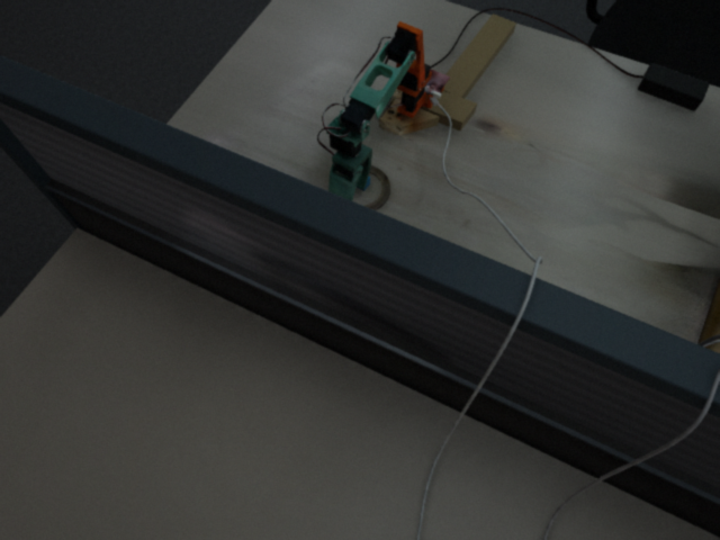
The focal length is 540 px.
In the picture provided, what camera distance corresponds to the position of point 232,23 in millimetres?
2188

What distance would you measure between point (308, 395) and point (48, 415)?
14.30 inches

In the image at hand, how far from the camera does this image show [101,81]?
2044mm

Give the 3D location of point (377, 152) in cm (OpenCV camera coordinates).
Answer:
(3.1, -21.0, 96.6)

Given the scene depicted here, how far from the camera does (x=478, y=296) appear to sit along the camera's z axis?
464mm

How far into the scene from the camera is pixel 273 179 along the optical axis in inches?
20.47

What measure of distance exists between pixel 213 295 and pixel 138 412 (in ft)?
0.647

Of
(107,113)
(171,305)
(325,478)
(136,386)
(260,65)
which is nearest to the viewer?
(107,113)

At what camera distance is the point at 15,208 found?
1786mm

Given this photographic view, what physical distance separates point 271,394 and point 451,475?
27.0 cm

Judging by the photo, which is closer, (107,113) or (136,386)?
(107,113)

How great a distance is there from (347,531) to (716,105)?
0.991m

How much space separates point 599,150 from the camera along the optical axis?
96.6 centimetres

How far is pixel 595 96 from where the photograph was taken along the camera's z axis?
102.5 cm

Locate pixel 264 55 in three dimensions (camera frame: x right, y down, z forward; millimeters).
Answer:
(-189, -426, 1077)

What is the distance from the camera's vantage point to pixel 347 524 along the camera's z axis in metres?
0.693

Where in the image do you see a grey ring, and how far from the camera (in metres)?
(381, 178), 0.936 metres

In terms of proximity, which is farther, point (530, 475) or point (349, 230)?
point (530, 475)
